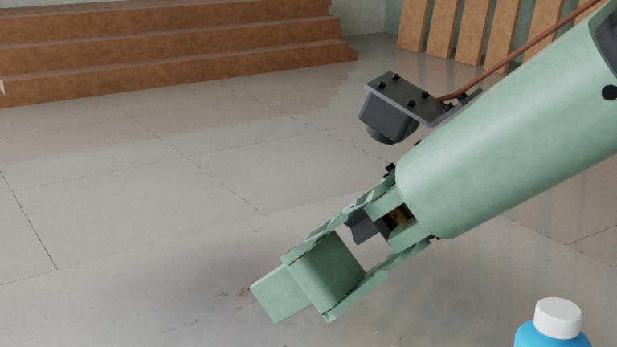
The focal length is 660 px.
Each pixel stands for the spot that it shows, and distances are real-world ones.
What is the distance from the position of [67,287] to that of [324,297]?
145.4 cm

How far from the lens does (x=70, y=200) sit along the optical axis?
2.056 meters

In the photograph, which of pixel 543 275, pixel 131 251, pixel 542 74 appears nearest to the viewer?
pixel 542 74

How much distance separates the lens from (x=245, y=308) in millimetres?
1495

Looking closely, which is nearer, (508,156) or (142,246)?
(508,156)

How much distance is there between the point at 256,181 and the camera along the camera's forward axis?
2214 mm

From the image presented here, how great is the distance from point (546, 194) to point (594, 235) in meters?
0.292

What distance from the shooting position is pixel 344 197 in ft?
6.835

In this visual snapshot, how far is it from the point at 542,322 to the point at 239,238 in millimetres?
1003

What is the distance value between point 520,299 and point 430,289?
0.208 metres

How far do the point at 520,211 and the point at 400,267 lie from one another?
539 mm

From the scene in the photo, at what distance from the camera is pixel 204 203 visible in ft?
6.691

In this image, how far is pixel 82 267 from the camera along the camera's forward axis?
166.8cm

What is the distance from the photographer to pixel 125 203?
203.6 cm

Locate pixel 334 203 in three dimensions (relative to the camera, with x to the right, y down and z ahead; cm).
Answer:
(8.1, 9.4, 204.2)

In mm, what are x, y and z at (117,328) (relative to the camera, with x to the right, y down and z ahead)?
(-413, 335, 1424)

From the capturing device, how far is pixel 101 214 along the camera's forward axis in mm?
1959

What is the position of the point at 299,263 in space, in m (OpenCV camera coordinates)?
(-0.004, 0.037, 0.266)

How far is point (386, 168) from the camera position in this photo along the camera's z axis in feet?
0.968

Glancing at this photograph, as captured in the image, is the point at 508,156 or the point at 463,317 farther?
the point at 463,317

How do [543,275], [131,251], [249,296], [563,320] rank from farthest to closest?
[131,251] → [543,275] → [249,296] → [563,320]

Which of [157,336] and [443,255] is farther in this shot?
[443,255]

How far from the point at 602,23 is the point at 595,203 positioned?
1.998 metres
